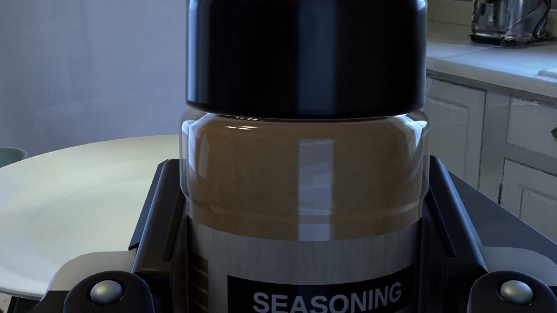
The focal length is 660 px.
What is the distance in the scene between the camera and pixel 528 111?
1588mm

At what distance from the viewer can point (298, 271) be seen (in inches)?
4.02

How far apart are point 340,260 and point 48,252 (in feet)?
0.561

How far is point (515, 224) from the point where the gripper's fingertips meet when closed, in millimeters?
169

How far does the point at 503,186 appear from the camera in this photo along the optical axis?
1.700 m

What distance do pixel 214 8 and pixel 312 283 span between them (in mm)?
45

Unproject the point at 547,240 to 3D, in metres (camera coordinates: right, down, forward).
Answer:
(0.106, 0.033, 0.261)

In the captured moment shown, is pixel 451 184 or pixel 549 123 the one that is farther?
pixel 549 123

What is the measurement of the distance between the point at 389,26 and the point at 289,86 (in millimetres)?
18

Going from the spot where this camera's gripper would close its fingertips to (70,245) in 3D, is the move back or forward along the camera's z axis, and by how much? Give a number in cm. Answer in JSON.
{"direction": "forward", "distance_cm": 11.2}

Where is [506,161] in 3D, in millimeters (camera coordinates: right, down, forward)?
(579, 12, 1677)

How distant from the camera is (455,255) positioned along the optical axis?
101 mm

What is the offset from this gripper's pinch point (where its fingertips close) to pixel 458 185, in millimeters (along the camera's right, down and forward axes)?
(83, 6, 184)

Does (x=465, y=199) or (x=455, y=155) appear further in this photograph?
(x=455, y=155)

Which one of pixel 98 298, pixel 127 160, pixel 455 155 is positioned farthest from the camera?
pixel 455 155

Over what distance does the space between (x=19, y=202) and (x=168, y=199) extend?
192 mm

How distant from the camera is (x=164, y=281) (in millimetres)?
99

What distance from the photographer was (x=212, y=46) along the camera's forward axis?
0.336 feet

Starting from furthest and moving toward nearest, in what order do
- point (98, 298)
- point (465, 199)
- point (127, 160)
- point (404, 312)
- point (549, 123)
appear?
1. point (549, 123)
2. point (127, 160)
3. point (465, 199)
4. point (404, 312)
5. point (98, 298)

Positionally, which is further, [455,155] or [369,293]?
[455,155]

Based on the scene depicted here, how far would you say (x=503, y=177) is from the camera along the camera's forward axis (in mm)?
1695

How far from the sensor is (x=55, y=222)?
0.271 meters

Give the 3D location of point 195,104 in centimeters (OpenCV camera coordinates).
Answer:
(-1.4, -0.9, 10.8)

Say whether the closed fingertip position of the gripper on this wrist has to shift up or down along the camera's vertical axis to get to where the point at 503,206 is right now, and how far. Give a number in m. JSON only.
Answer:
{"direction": "down", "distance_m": 0.121}

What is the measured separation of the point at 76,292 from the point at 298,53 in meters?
0.046

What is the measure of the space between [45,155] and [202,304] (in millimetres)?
234

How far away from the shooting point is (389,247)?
106mm
